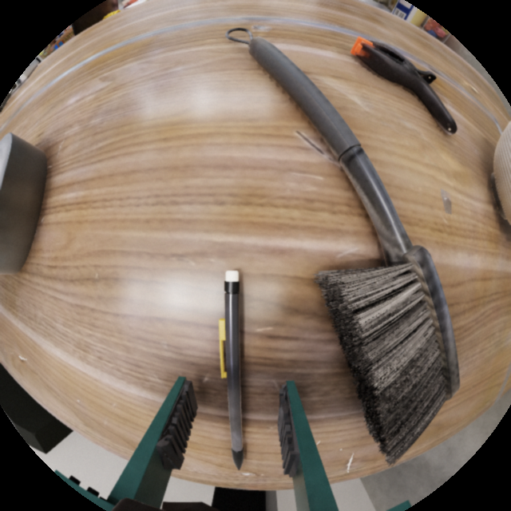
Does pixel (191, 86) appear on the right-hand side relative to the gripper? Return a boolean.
false
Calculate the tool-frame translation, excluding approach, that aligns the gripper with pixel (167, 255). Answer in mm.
left by 37; up by 73
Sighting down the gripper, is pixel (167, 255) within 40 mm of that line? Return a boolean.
false
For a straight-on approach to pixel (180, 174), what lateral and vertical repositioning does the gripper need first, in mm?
left by 32; up by 118
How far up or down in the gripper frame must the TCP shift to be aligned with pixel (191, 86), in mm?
up by 195
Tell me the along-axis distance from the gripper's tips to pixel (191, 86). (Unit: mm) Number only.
46
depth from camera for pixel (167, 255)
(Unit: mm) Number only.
103
